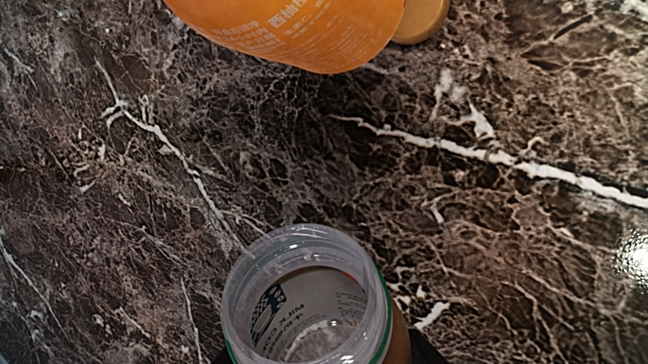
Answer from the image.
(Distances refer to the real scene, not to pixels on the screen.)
Measure the straight-line distance from the spot at x=621, y=346 to the spot at x=134, y=117. -> Approximately 35 cm.
Measure the straight-line distance from the spot at x=353, y=206 to the spot at x=186, y=141. -> Approximately 14 cm.
Measure the straight-line distance from the spot at x=341, y=315 to the spot at x=160, y=153. -> Approximately 21 cm.
Which is further off, the spot at x=341, y=315 or the spot at x=353, y=206? -> Looks like the spot at x=353, y=206.
Pick the farther one: the spot at x=160, y=153 or the spot at x=621, y=346. -> The more distant is the spot at x=160, y=153.
Tell me the distance between the camera and the spot at x=578, y=92. -> Roughly 19 cm.
Give the depth of the spot at x=186, y=141 relative to the camera. -> 30 cm.
What's the distance to the spot at x=134, y=117 from the camera position? -> I'd say 32 cm.
